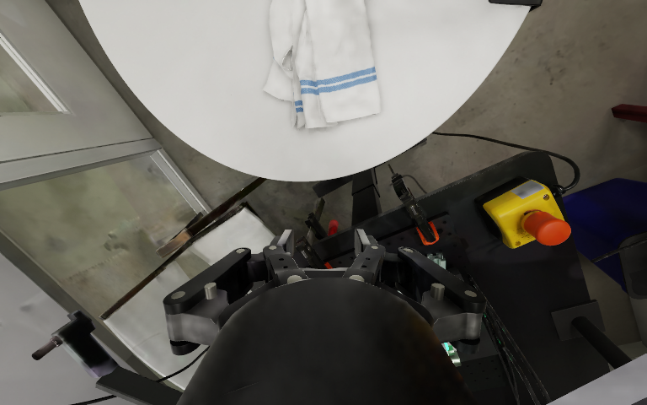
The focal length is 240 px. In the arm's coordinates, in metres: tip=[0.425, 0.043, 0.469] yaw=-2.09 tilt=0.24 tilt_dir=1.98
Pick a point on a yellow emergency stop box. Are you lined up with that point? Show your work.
Yellow emergency stop box: pixel (505, 208)
Spot straight below the gripper: (347, 152)
Gap right in the image ≈ 0.237 m
Gap up in the image ≈ -0.037 m
Image right, in the arm's axes = (cos(yaw), sin(yaw)) = (cos(-2.09), sin(-2.09)) = (-0.496, -0.868)
Image up, in the arm's axes = (-sin(yaw), cos(yaw)) = (0.868, -0.496)
Move = gap right * image right + gap up * image up = 0.237 * (-0.496, -0.868) + (-0.037) * (0.868, -0.496) = (-0.150, -0.187) m
New position = tip + move = (0.425, 0.043) + (-0.150, -0.187) = (0.275, -0.144) m
Length of the move = sqrt((-0.150)^2 + (-0.187)^2) = 0.240 m
Lined up (within 0.02 m)? 0.240 >= 0.02, so no
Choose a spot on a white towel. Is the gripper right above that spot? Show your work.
White towel: pixel (301, 72)
Spot straight below the gripper: (347, 152)
Gap right in the image ≈ -0.092 m
Gap up in the image ≈ 0.159 m
Image right, in the arm's axes = (cos(yaw), sin(yaw)) = (cos(-2.09), sin(-2.09)) = (-0.496, -0.868)
Image up, in the arm's axes = (-sin(yaw), cos(yaw)) = (0.868, -0.496)
Move = gap right * image right + gap up * image up = -0.092 * (-0.496, -0.868) + 0.159 * (0.868, -0.496) = (0.184, 0.001) m
New position = tip + move = (0.425, 0.043) + (0.184, 0.001) = (0.609, 0.044) m
Length of the move = sqrt(0.184^2 + 0.001^2) = 0.184 m
Lined up (within 0.02 m)? 0.184 >= 0.02, so no
